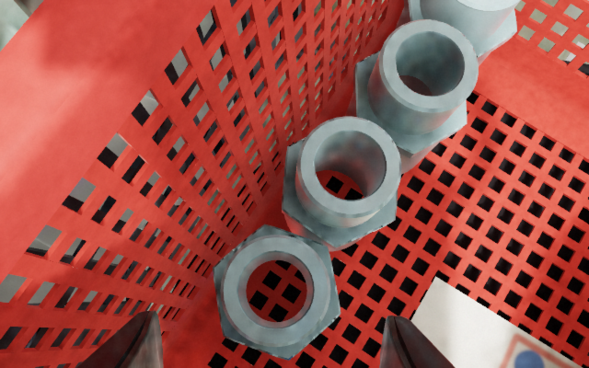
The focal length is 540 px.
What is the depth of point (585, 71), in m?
0.210
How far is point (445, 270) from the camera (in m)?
0.185
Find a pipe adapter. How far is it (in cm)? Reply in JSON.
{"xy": [319, 291], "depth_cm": 12.2}
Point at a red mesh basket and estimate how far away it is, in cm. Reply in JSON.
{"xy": [69, 74], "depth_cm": 6.7}
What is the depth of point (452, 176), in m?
0.200
